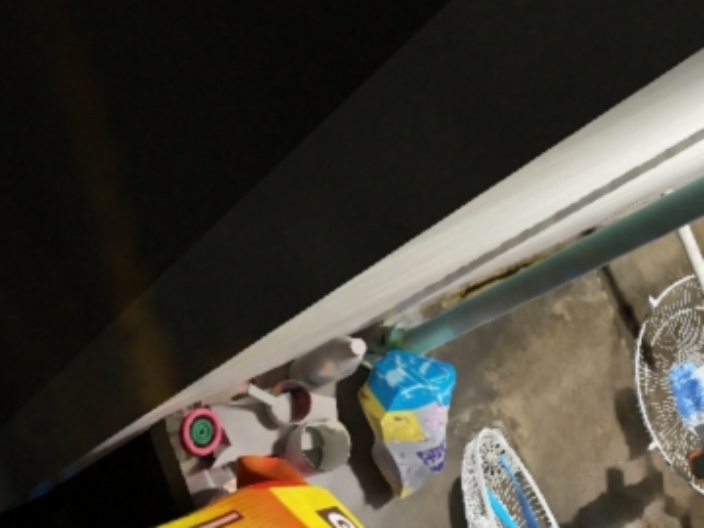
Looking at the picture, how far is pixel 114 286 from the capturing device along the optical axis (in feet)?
5.29

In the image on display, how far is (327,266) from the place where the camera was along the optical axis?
45.60 inches

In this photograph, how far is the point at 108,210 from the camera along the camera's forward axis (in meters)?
1.54

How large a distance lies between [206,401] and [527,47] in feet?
4.01

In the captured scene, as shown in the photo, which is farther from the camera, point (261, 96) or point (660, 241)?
point (660, 241)

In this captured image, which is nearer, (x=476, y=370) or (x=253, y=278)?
(x=253, y=278)

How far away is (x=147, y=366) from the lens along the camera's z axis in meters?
1.61

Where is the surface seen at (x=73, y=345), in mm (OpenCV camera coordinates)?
(-383, 112, 1822)

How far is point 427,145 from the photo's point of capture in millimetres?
973

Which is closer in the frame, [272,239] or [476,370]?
[272,239]

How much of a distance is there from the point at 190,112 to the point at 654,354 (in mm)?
1299

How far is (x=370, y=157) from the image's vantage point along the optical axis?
1.04m

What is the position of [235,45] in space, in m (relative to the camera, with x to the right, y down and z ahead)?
(-0.101, -0.190, 1.160)

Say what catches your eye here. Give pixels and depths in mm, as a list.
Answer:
- blue yellow bag (403, 419): 1979 mm

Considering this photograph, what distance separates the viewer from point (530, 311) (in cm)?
227.7

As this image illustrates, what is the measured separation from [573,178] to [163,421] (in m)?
0.96

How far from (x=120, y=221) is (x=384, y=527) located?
2.505ft

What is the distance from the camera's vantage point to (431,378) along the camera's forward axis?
1979mm
